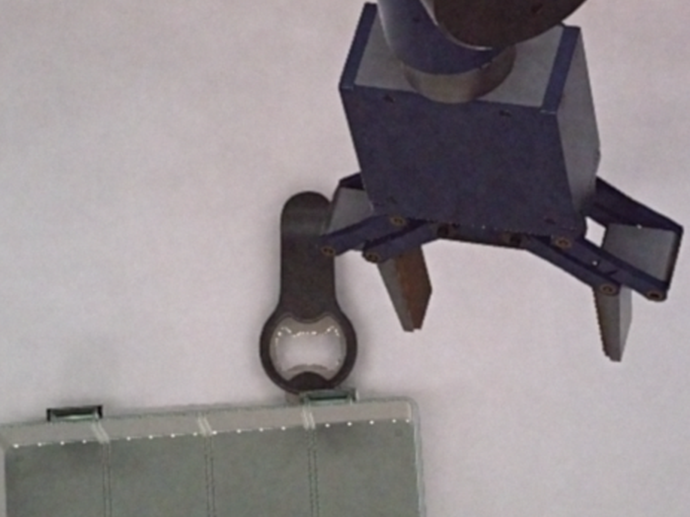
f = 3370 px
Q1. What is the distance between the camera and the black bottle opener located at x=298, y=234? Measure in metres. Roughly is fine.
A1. 1.6m

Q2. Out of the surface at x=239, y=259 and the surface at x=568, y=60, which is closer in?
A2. The surface at x=568, y=60

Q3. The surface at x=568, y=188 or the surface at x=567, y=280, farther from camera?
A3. The surface at x=567, y=280

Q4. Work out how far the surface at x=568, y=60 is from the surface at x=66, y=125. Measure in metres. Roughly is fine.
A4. 0.4m

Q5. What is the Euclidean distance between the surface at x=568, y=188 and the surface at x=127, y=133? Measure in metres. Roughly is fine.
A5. 0.4m

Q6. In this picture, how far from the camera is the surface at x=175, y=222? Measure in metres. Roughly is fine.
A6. 1.6m

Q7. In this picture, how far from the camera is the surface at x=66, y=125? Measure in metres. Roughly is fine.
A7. 1.6m

